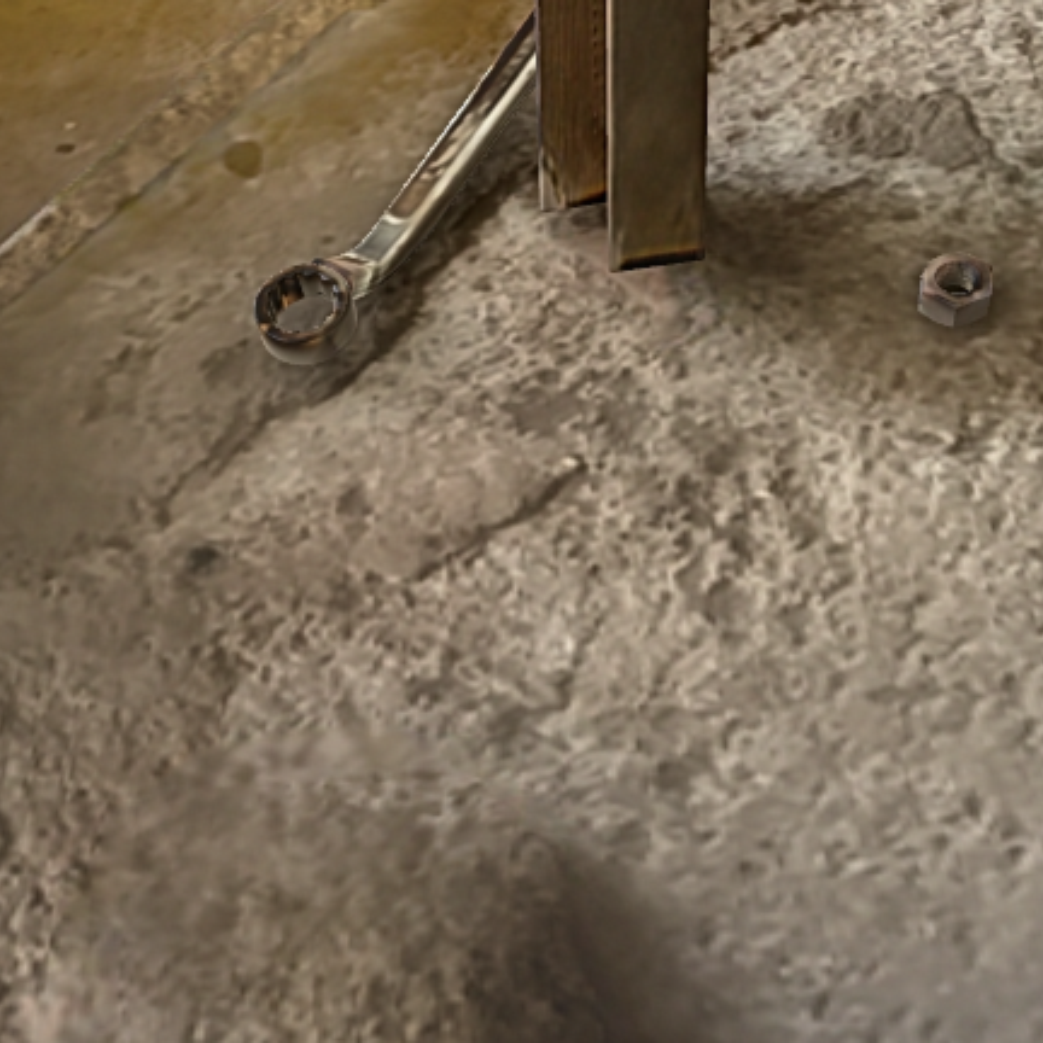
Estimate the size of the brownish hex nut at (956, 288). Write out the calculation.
Real size ≈ 1.7 cm
Edge pixels: (919, 288), (991, 288)
Size in pixels = 991 - 919 = 72 px
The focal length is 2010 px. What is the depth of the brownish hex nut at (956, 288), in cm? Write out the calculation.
Distance = focal length · real size / size in pixels = 2010 · 1.7 / 72 = 47.5 cm
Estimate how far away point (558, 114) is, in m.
0.54
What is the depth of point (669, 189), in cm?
50.0
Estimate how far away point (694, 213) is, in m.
0.50
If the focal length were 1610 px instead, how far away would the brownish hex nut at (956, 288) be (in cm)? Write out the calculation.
Distance = focal length · real size / size in pixels = 1610 · 1.7 / 72 = 38.0 cm
